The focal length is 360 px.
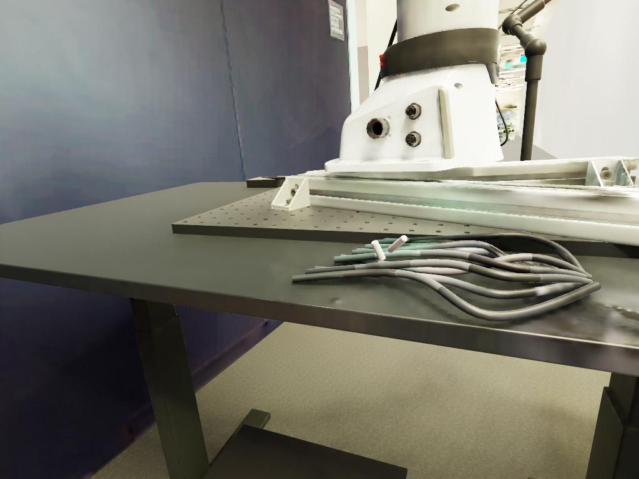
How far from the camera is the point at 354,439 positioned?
3.525 feet

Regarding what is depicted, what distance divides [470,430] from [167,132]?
4.333 ft

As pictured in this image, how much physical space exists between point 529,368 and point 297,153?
1355 millimetres

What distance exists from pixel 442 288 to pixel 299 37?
182.5 cm

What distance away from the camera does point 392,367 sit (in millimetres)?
1391

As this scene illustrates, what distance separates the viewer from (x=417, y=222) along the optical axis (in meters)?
0.377

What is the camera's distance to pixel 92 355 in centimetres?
99.4

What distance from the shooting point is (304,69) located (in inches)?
70.14

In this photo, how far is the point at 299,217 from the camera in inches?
17.23

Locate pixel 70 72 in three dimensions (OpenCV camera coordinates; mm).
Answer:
(-626, -419, 894)

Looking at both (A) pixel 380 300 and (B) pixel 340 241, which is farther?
(B) pixel 340 241

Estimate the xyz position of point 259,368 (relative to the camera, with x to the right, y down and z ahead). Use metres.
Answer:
(-0.242, 0.523, 1.446)

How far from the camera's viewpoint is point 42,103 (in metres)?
0.849

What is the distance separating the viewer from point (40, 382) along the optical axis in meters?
0.889

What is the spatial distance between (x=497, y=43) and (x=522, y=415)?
1.144 metres

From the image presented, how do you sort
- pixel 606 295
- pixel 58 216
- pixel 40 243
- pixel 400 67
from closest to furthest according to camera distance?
pixel 606 295
pixel 400 67
pixel 40 243
pixel 58 216

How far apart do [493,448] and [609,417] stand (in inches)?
25.90

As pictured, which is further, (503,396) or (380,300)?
(503,396)

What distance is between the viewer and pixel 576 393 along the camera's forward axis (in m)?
1.187

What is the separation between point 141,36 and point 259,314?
1.129 meters

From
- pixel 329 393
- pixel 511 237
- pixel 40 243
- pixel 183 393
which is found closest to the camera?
pixel 511 237

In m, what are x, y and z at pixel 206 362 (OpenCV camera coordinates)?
(-0.432, 0.470, 1.366)

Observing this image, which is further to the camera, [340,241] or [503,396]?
[503,396]
